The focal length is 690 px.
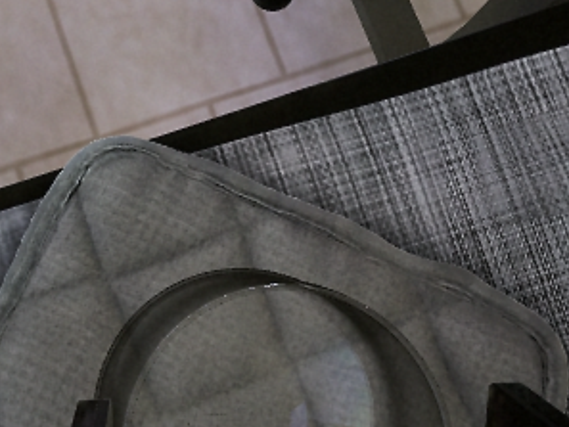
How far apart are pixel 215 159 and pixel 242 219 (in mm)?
28

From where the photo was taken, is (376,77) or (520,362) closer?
(520,362)

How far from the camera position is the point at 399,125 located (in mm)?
291

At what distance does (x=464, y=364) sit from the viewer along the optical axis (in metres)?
0.266

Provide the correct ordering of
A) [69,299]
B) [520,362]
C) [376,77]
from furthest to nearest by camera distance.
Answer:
[376,77]
[520,362]
[69,299]

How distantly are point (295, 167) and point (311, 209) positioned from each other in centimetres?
2.2

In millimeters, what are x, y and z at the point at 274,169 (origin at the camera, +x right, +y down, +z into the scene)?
(-5, -17, 277)

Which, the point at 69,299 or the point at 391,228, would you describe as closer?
the point at 69,299

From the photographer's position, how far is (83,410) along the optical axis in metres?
0.137

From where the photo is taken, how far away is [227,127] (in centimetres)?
27.7

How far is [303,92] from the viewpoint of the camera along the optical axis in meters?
0.287

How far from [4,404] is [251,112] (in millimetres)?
147

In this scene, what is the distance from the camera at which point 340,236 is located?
10.50 inches

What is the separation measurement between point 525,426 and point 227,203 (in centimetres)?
14.1

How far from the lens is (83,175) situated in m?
0.251

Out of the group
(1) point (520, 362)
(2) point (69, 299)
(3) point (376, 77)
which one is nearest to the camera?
(2) point (69, 299)

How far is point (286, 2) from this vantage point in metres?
0.427

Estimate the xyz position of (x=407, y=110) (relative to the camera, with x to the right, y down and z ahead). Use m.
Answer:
(0.048, -0.042, 0.292)

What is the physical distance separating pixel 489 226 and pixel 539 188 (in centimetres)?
2.6

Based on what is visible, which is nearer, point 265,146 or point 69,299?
point 69,299

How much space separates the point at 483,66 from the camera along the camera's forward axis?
304mm

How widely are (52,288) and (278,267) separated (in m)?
0.084

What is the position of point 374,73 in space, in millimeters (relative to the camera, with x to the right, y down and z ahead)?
(35, -57, 294)
